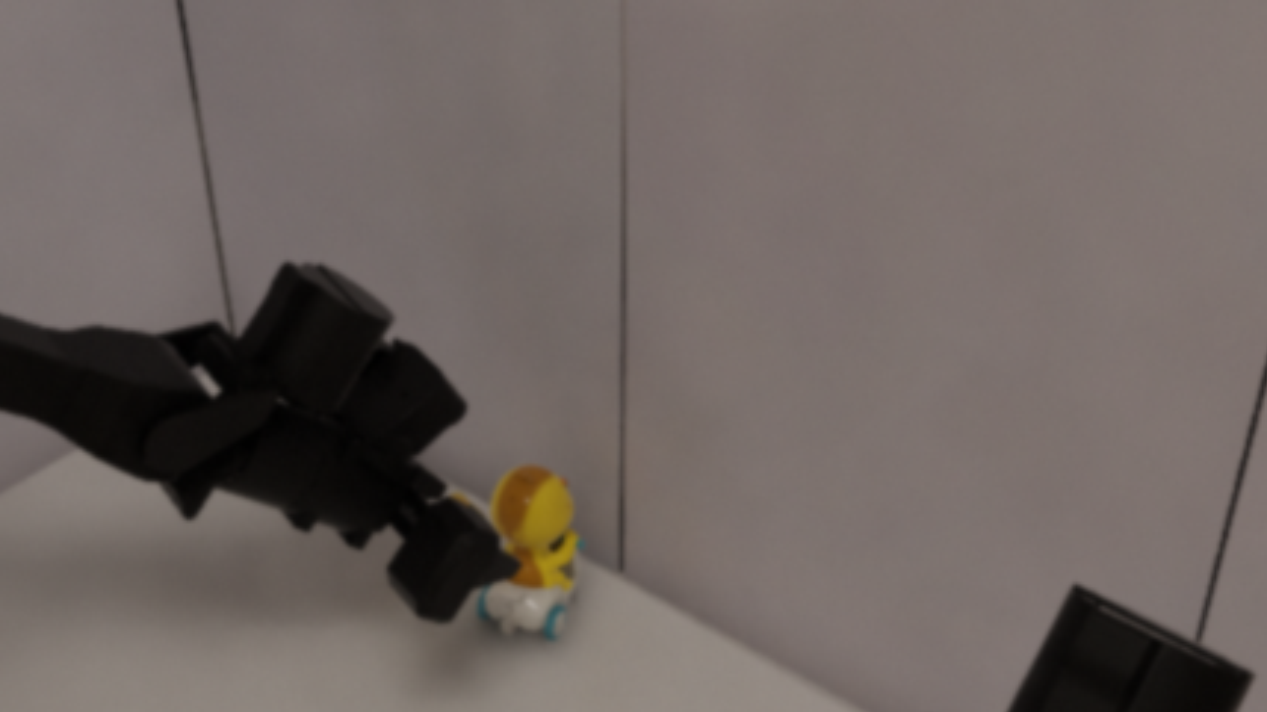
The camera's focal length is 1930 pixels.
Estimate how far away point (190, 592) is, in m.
1.33
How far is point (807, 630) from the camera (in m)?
1.24
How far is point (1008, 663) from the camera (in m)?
1.13
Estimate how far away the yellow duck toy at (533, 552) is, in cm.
133.4
